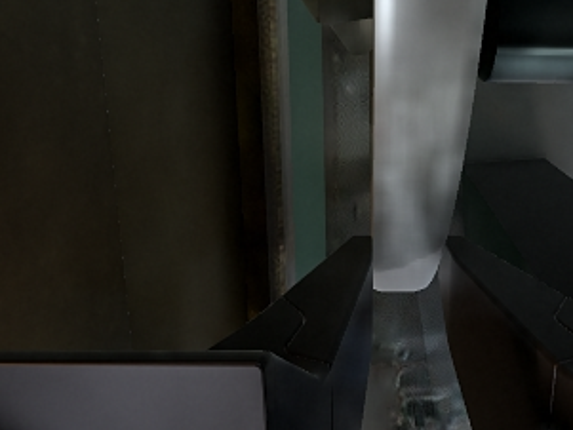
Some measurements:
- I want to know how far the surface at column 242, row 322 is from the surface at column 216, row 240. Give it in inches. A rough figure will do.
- 4 inches.
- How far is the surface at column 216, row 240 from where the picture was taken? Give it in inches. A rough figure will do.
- 12 inches.
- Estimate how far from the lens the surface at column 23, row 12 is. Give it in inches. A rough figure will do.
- 5 inches.
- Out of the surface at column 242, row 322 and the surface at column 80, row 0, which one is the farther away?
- The surface at column 242, row 322.
